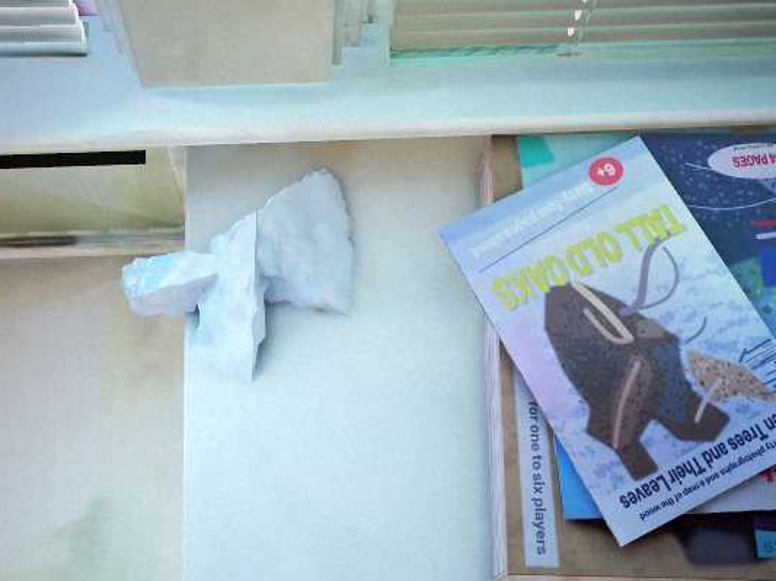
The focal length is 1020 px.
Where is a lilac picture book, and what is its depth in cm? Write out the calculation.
Location: (600, 306)
Edge pixels: (545, 179), (725, 490)
Size in the image = √((725 − 545)² + (490 − 179)²) = 359 px
True size ≈ 22.2 cm
Distance = focal length × true size / size in the image = 1020 × 22.2 / 359 = 63.1 cm
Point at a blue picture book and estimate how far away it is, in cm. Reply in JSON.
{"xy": [722, 182], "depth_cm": 67.8}
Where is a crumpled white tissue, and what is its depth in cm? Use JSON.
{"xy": [290, 233], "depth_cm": 68.2}
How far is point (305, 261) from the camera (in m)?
0.69
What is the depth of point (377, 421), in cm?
68.3
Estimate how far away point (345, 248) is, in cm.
71.5
